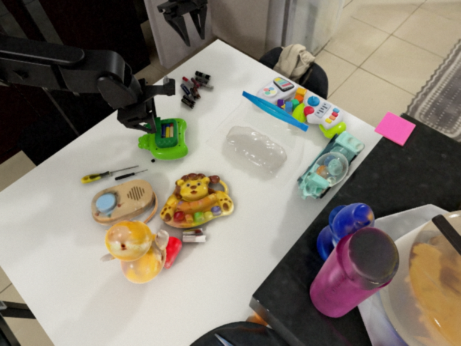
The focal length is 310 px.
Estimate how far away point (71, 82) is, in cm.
57.8
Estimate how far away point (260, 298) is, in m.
0.53
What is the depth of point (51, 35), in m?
1.08
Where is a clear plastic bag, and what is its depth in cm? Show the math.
Location: (280, 134)
Edge pixels: (227, 116), (301, 162)
Span in the image = √((301 − 227)² + (162 − 116)²) = 87 px
Actual span ≈ 22.2 cm
Depth = focal length × actual span ÷ span in the image = 310 × 22.2 ÷ 87 = 79.1 cm
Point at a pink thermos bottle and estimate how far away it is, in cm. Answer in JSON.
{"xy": [325, 294], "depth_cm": 44.9}
